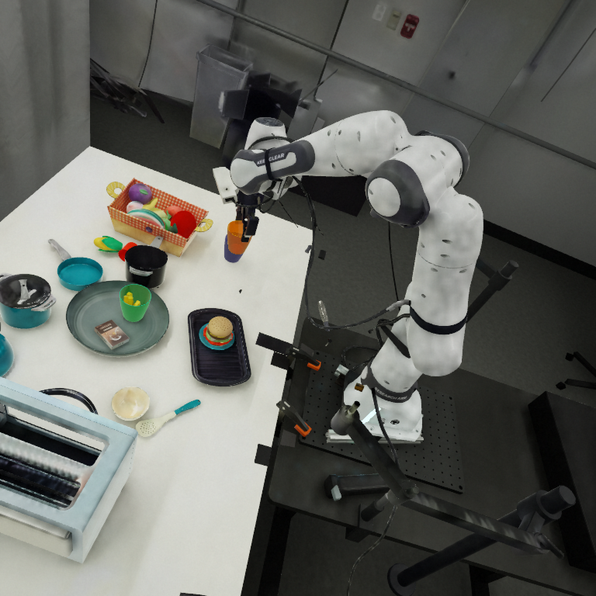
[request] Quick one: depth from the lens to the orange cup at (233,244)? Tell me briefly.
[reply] Roughly 51.3 inches.
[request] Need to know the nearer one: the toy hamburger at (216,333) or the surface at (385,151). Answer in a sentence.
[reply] The nearer one is the surface at (385,151).
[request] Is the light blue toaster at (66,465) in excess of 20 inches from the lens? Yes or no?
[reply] yes
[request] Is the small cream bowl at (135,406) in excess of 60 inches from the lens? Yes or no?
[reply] no
